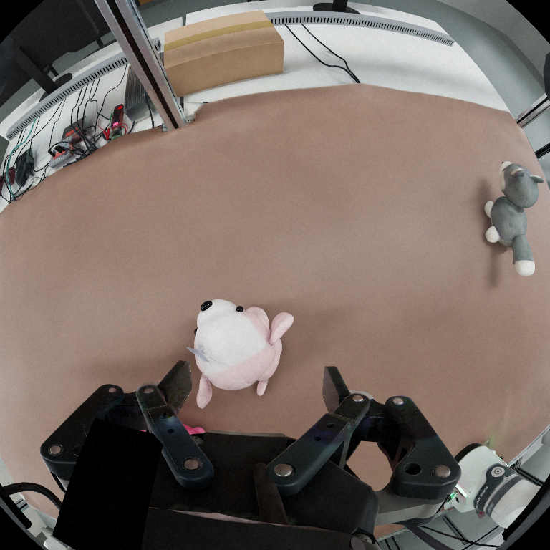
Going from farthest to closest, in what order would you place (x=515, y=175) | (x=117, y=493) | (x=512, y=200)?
(x=512, y=200), (x=515, y=175), (x=117, y=493)

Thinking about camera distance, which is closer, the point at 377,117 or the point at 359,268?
the point at 359,268

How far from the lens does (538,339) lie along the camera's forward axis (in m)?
0.417

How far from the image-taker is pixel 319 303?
430mm

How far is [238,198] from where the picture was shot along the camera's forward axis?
1.477 ft

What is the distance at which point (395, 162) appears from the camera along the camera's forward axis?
1.515ft

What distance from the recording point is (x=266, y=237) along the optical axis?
44.2 cm

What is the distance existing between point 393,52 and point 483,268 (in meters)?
0.749

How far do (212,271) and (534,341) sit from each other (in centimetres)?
89.6

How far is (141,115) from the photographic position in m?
0.476

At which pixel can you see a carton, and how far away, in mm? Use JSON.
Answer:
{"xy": [198, 61], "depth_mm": 401}

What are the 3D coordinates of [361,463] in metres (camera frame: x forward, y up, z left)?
(0.394, -0.398, -0.182)

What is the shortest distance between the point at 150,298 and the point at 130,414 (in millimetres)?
380

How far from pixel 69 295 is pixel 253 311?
17.34 inches

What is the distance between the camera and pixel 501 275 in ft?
1.431

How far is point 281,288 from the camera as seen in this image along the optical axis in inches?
17.04

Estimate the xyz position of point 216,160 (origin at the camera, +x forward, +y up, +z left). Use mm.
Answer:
(460, 235, 119)

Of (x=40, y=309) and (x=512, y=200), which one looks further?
(x=40, y=309)
